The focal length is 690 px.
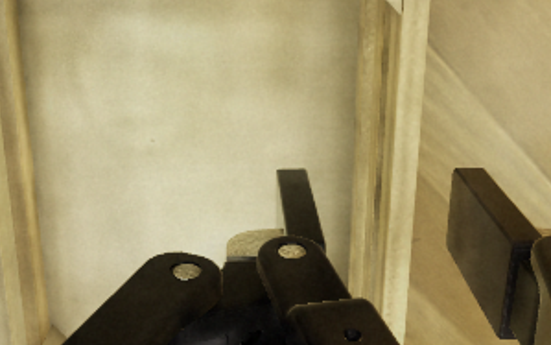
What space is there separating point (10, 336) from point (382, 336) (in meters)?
0.138

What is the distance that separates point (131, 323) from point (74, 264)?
131 mm

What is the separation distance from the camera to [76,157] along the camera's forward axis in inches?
8.30

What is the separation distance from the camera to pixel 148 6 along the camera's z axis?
19.4 centimetres

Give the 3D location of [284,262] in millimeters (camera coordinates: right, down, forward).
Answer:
(1, 15, 118)

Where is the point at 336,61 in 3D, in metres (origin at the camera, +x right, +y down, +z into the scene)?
(0.018, -0.032, 0.202)

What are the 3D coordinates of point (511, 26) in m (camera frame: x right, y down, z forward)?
(0.068, -0.042, 0.203)

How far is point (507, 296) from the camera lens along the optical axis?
0.139 m

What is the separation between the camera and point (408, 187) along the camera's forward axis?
156mm

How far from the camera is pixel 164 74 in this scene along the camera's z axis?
20.2 cm

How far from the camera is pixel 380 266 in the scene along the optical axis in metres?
0.170

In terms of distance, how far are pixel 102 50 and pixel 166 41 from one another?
0.76 inches

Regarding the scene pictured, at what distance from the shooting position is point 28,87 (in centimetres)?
20.2

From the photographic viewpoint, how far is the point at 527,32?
8.03 inches

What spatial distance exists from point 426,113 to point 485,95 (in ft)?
0.058

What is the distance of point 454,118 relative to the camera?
0.700 feet
